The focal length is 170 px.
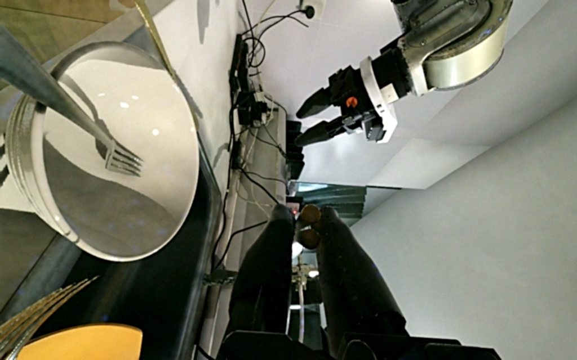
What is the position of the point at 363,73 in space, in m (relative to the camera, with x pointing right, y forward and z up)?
(0.076, 0.177, 0.108)

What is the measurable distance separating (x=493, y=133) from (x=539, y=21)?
0.780 meters

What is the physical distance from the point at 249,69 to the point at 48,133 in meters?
0.962

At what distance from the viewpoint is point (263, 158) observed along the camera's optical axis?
905 millimetres

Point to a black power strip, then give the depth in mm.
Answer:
[242, 61], 711 mm

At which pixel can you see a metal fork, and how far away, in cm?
(21, 320), 6.9 cm

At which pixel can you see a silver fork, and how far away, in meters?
(16, 75), 0.062 meters

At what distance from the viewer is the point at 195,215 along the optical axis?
1.772ft

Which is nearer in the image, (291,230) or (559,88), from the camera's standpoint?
(291,230)

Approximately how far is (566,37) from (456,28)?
1.462 meters

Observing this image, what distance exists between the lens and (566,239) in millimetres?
1071

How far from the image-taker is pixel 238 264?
62.8 centimetres

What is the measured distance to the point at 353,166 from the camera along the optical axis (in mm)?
1637

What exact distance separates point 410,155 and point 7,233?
6.275 ft

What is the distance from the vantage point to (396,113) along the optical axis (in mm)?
1151

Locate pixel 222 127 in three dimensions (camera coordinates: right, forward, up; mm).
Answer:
(-229, 605, 183)

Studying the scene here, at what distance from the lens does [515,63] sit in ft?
2.981

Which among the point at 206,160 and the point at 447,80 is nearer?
the point at 447,80

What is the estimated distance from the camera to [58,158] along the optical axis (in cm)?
13.1

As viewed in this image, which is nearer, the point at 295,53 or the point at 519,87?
the point at 295,53
